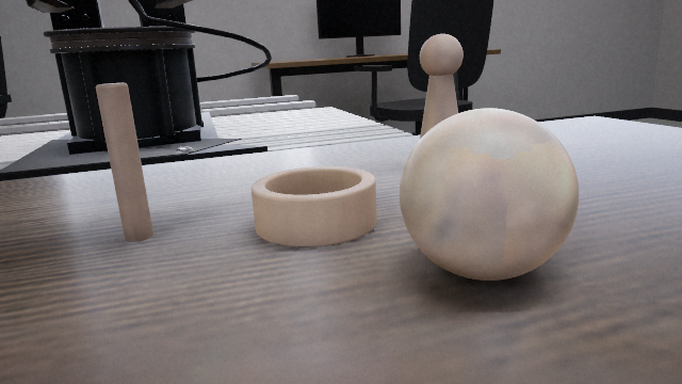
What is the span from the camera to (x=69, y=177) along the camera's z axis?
0.251 metres

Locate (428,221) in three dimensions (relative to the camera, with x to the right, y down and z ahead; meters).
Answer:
(0.019, 0.006, 0.105)

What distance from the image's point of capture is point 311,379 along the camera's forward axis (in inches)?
3.37

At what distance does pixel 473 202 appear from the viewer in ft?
0.323

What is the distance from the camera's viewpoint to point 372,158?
256mm

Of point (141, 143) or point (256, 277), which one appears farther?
point (141, 143)

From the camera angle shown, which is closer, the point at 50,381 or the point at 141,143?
the point at 50,381

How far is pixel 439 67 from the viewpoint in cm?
21.7

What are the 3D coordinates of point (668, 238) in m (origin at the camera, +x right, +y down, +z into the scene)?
(0.092, 0.013, 0.136)

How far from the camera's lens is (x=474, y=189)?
9.8 cm

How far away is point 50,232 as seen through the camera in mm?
170

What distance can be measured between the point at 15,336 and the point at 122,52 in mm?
250

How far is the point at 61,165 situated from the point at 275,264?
219mm

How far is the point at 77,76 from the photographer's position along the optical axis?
31.8 centimetres

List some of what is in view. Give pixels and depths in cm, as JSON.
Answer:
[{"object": "wooden ball", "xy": [477, 168], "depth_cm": 9.9}, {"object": "thin wooden dowel", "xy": [131, 185], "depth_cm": 15.1}, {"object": "wooden ring", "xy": [326, 208], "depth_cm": 14.0}]

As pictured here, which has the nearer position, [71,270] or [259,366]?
[259,366]

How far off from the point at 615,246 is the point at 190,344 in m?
0.113
